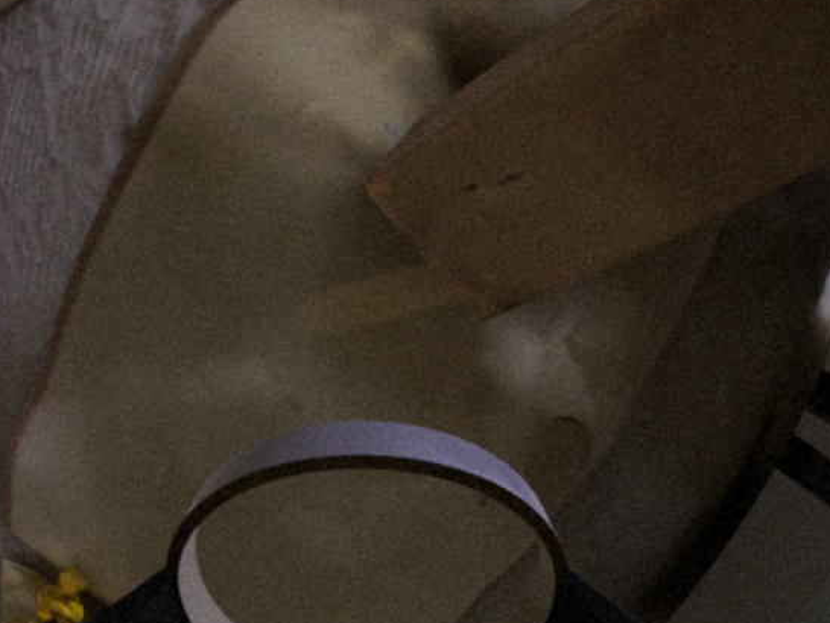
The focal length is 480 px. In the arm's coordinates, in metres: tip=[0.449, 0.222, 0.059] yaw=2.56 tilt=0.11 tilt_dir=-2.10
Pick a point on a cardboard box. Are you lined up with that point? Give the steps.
Cardboard box: at (537, 193)
Where the gripper would land: (373, 377)
Offset right in the picture ≈ 0.047 m
Offset up in the picture ≈ 0.083 m
Picture right, in the arm's axes = (cos(yaw), sin(yaw)) = (cos(2.56), sin(2.56)) = (-0.836, 0.549)
Picture up, in the arm's axes = (-sin(yaw), cos(yaw)) = (-0.549, -0.836)
Move = offset right * picture right + offset up * picture up = 0.047 * (-0.836, 0.549) + 0.083 * (-0.549, -0.836) = (-0.085, -0.044) m
New position = tip + move = (0.449, 0.222) + (-0.085, -0.044) = (0.364, 0.178) m
Distance to move = sqrt((-0.085)^2 + (-0.044)^2) = 0.096 m
Lined up (within 0.02 m)? 0.096 >= 0.02, so no
